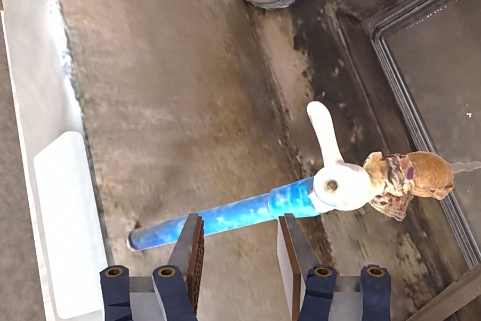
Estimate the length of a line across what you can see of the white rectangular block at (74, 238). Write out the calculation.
Physical size ~ 16.5 cm
Opposite edges: (58, 137), (86, 312)
Apparent size = sqrt((86 - 58)**2 + (312 - 137)**2) = 177 px
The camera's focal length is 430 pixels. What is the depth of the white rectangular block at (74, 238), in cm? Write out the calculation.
Depth = focal length * physical size / apparent size = 430 * 16.5 / 177 = 40.1 cm
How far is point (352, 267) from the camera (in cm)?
65.3
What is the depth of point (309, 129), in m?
0.710
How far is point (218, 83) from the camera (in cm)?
63.8
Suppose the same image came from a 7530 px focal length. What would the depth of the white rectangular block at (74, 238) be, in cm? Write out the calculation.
Depth = focal length * physical size / apparent size = 7530 * 16.5 / 177 = 701.9 cm
